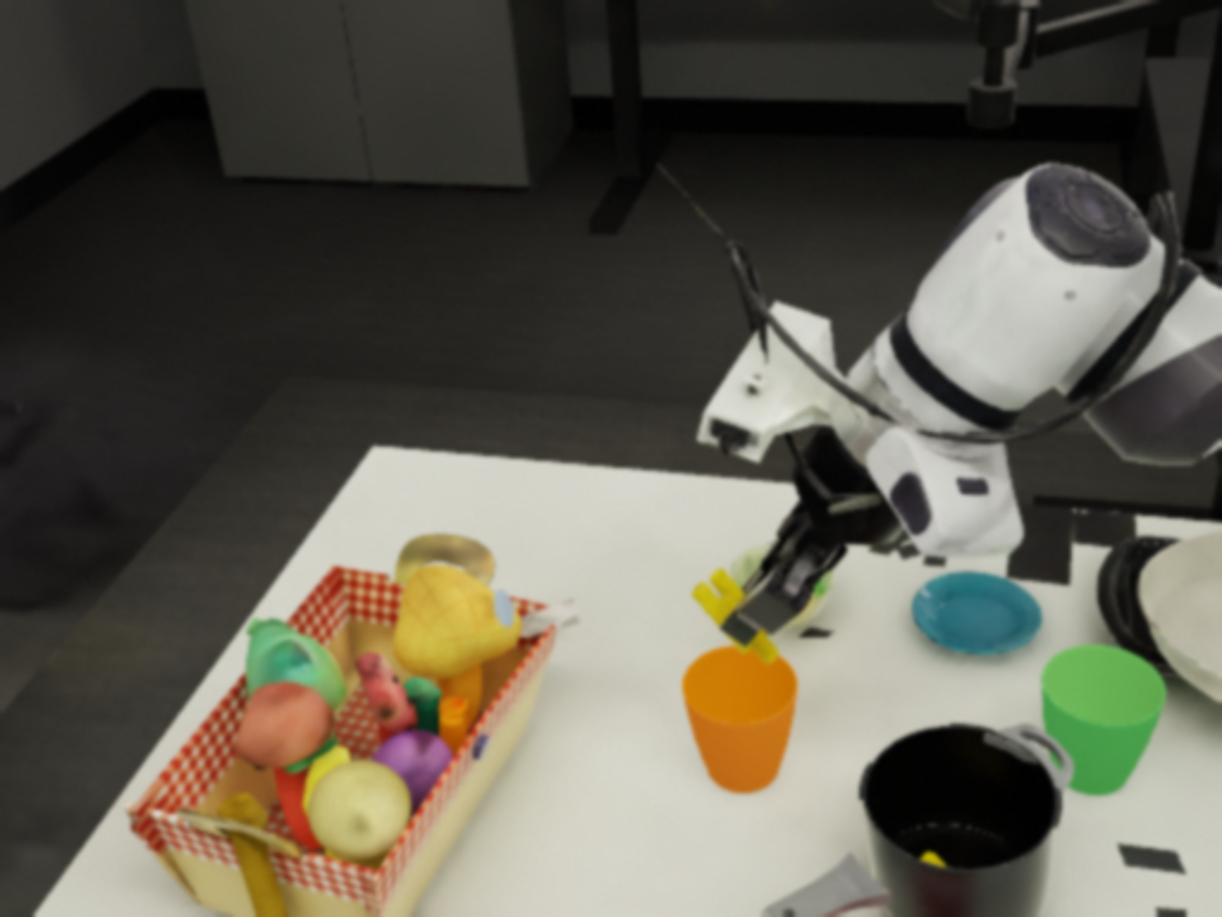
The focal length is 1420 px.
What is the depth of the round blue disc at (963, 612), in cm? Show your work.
Actual span ~ 9.8 cm
Edges: (911, 612), (1040, 612)
Apparent span = 1040 - 911 = 129 px
Distance from the camera = focal length * actual span / apparent span = 1420 * 9.8 / 129 = 107.9 cm
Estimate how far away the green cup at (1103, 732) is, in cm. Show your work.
Actual span ~ 9.9 cm
Edges: (1103, 644), (1103, 795)
Apparent span = 795 - 644 = 151 px
Distance from the camera = focal length * actual span / apparent span = 1420 * 9.9 / 151 = 93.1 cm
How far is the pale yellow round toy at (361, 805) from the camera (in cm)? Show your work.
Actual span ~ 5.9 cm
Edges: (330, 852), (387, 766)
Apparent span = sqrt((387 - 330)**2 + (852 - 766)**2) = 103 px
Distance from the camera = focal length * actual span / apparent span = 1420 * 5.9 / 103 = 81.3 cm
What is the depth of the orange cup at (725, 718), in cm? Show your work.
Actual span ~ 6.9 cm
Edges: (687, 718), (791, 718)
Apparent span = 791 - 687 = 104 px
Distance from the camera = focal length * actual span / apparent span = 1420 * 6.9 / 104 = 94.2 cm
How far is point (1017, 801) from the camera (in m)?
0.900
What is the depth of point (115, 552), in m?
2.586
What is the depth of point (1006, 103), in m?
1.156
